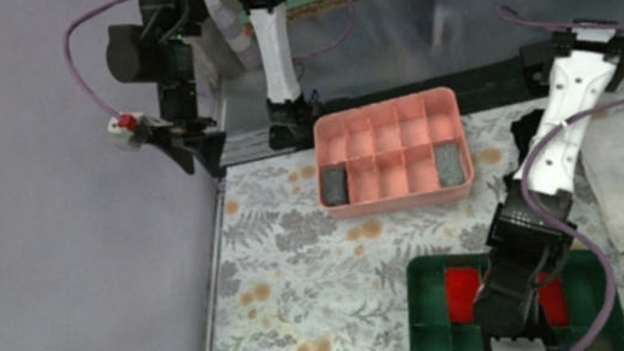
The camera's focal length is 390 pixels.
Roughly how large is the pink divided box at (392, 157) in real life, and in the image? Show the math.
Physical size ≈ 31.8 cm
Edge pixels: (316, 176), (466, 140)
Size in pixels = sqrt((466 - 316)^2 + (176 - 140)^2) = 154 px
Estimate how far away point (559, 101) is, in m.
0.470
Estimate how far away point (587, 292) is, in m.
0.672
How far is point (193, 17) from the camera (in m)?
0.541
